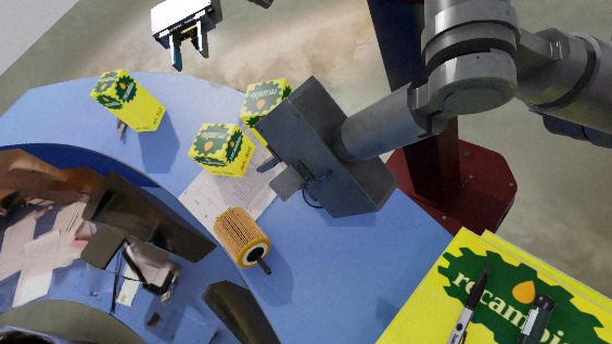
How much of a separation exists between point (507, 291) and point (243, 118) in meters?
0.438

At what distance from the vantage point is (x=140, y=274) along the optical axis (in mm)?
1114

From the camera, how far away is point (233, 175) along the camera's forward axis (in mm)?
706

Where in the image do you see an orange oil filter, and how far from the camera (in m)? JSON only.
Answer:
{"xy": [241, 236], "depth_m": 0.570}

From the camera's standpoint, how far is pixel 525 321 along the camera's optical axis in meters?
0.344

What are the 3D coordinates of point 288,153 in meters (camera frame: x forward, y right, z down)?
(0.381, -0.020, -0.020)

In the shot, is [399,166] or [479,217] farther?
[399,166]

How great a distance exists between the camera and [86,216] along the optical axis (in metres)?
1.138

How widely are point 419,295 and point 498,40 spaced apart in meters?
0.289

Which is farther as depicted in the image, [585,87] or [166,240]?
[166,240]

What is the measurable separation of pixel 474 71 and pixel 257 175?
0.527 m

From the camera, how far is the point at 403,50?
801 mm

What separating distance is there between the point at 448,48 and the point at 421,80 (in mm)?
41

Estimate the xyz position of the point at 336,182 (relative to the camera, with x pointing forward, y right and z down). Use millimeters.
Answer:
(361, 31, 11)

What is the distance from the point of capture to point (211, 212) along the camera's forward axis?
2.271 ft

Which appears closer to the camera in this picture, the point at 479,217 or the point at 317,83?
the point at 317,83

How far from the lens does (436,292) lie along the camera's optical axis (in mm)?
395

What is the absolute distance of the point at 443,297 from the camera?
390mm
